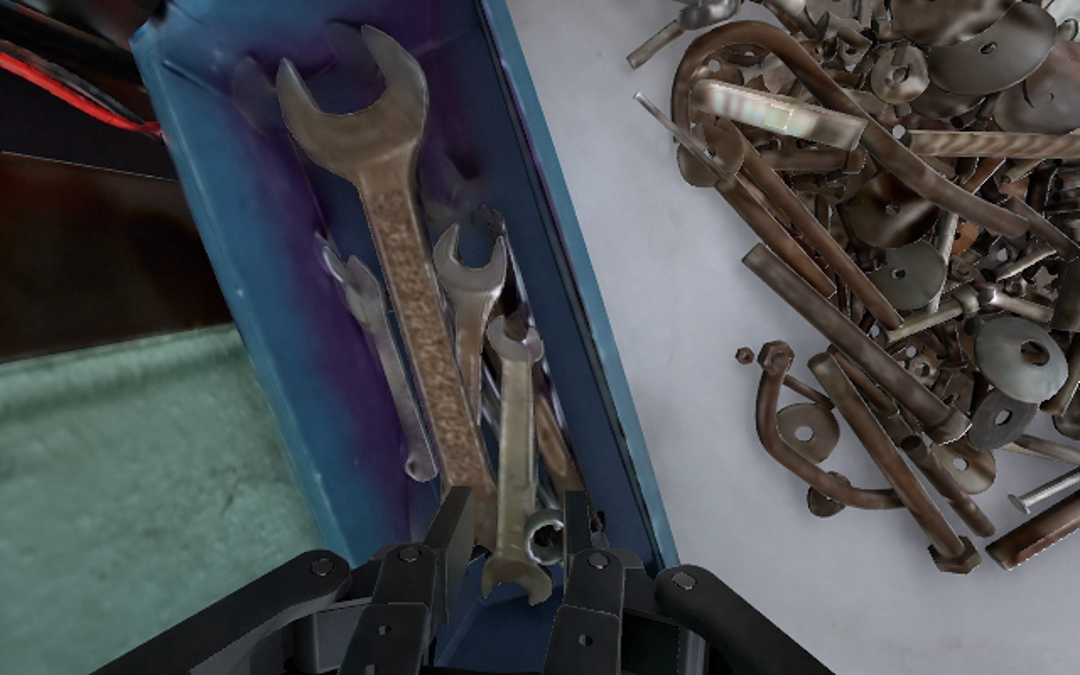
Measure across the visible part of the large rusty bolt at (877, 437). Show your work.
Actual size ≈ 10.7 cm
Endpoints: (820, 352), (967, 573)
Apparent size = √((967 - 820)² + (573 - 352)²) = 265 px
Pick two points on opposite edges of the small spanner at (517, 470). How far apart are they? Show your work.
Actual size ≈ 10.5 cm
Endpoints: (517, 339), (517, 583)
Apparent size = 583 - 339 = 244 px
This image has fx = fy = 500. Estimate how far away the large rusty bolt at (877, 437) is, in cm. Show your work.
Depth = focal length · actual size / apparent size = 500 · 10.7 / 265 = 20.2 cm
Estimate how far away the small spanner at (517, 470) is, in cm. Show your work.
Depth = focal length · actual size / apparent size = 500 · 10.5 / 244 = 21.5 cm
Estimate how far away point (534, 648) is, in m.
0.21
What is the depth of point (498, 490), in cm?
20.9
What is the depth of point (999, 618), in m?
0.21
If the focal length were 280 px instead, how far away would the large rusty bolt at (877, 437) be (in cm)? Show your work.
Depth = focal length · actual size / apparent size = 280 · 10.7 / 265 = 11.3 cm
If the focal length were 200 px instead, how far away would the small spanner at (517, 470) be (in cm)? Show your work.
Depth = focal length · actual size / apparent size = 200 · 10.5 / 244 = 8.6 cm
